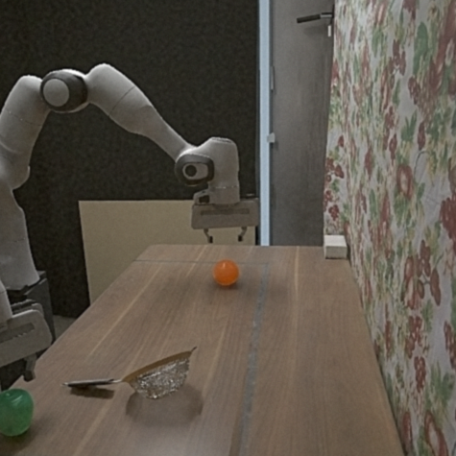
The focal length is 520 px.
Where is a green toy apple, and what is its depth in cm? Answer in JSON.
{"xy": [16, 401], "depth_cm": 87.7}
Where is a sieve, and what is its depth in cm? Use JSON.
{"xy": [130, 380], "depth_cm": 95.6}
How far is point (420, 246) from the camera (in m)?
0.81
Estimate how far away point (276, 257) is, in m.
1.82
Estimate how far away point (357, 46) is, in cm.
135.8
